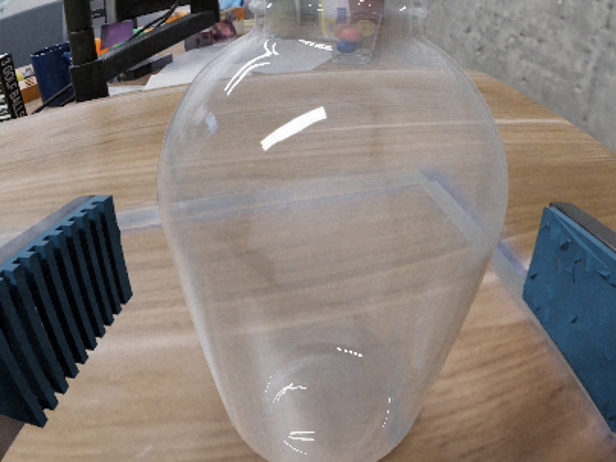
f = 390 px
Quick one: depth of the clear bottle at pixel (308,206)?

About 4.1 cm.

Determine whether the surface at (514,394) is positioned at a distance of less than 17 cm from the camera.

Yes.

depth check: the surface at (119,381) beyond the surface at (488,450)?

Yes.

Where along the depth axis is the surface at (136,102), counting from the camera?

About 36.5 cm.

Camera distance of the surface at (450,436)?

About 11.4 cm.

